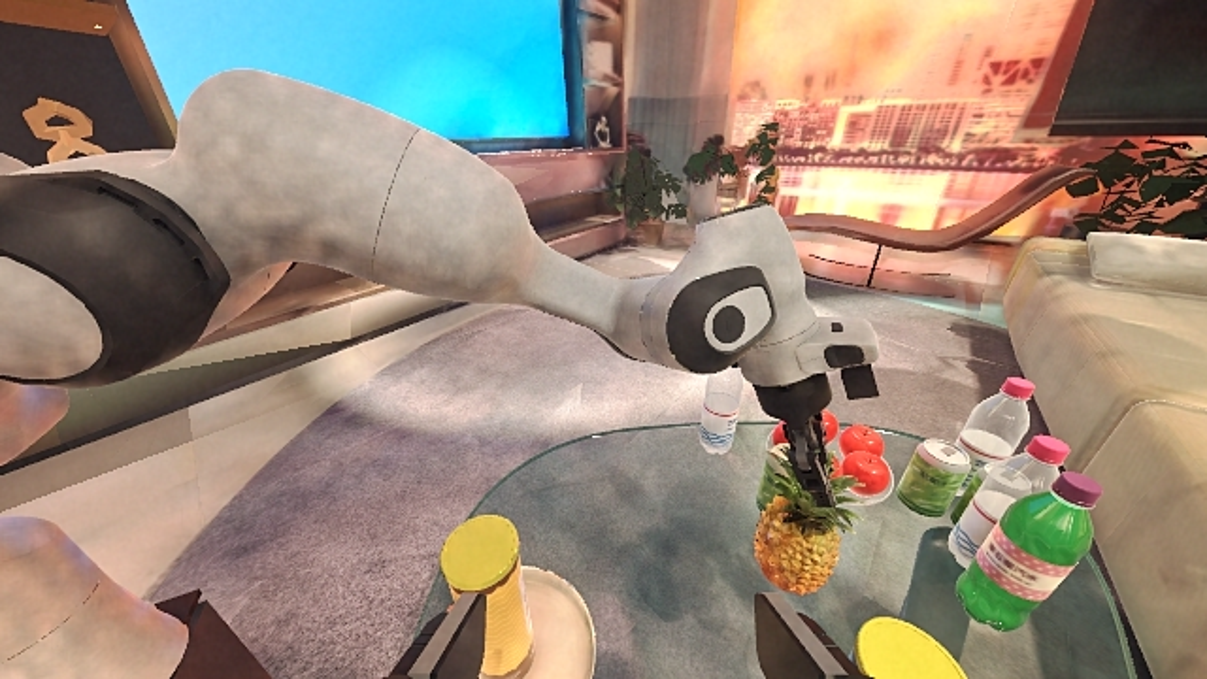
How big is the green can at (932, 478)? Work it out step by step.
Actual size ≈ 12.3 cm
Edges: (916, 512), (951, 443)
Apparent size = √((951 − 916)² + (512 − 443)²) = 77 px
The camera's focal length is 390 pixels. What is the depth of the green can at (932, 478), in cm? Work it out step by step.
Distance = focal length × actual size ÷ apparent size = 390 × 12.3 ÷ 77 = 62.3 cm
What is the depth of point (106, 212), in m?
0.178
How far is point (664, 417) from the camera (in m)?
1.453
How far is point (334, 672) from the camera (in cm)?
76.6
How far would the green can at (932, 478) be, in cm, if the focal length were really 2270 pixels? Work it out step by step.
Distance = focal length × actual size ÷ apparent size = 2270 × 12.3 ÷ 77 = 362.6 cm
